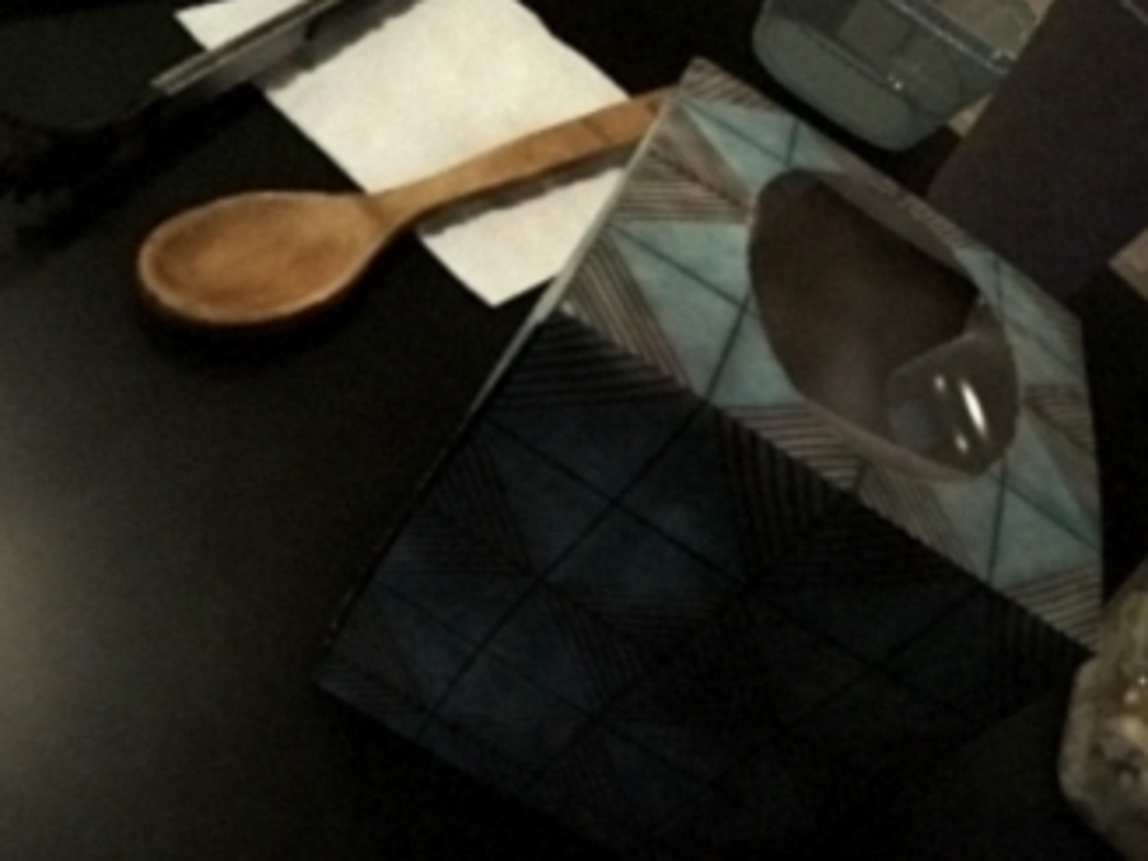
The camera is separated from the clear container at (x=1139, y=761) by 34.5 centimeters.
End to end, the patterned tissue box at (x=817, y=505) spans about 16.3 centimeters.
Checking the empty clear plastic container at (x=932, y=19) against the patterned tissue box at (x=817, y=505), the farther from the camera turns out to be the empty clear plastic container.
